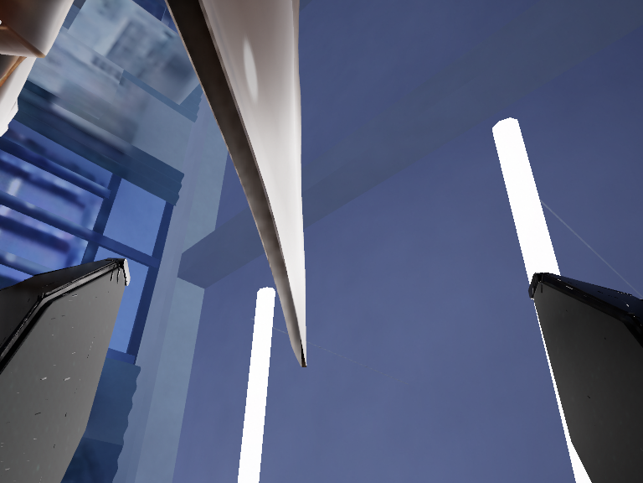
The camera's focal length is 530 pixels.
What's the depth of the spot at pixel column 555, row 303 in this frame?
A: 21 mm B: 45 mm C: 98 mm D: 212 mm
Answer: C
What's the depth of the spot at pixel column 19, row 38 in this frame?
A: 1244 mm B: 614 mm C: 1771 mm D: 874 mm
Answer: D
What's the depth of the spot at pixel column 16, row 82 in this frame?
A: 296 mm B: 565 mm C: 1078 mm D: 2057 mm
Answer: C
What's the depth of the spot at pixel column 583, row 338 in this frame?
A: 56 mm B: 88 mm
Answer: B
What's the depth of the spot at pixel column 622, row 433 in this frame?
A: 77 mm B: 122 mm
Answer: A
What's the depth of the spot at pixel column 594, row 458 in this frame?
A: 84 mm B: 44 mm
Answer: A
Let me know whether the spot at pixel column 597, row 314 is farther from the camera than 100 mm.
A: Yes B: No
Answer: B
The spot at pixel column 583, row 338 to the spot at pixel column 19, row 38, how far?
A: 485 mm B: 1015 mm C: 1470 mm D: 702 mm
Answer: B
